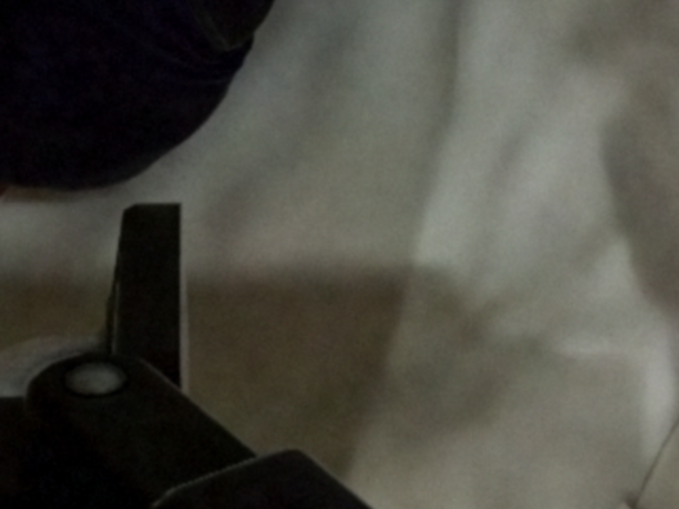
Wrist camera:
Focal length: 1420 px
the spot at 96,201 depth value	41.8 cm
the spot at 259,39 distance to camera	39.3 cm
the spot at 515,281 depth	30.6 cm
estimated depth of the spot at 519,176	31.7 cm
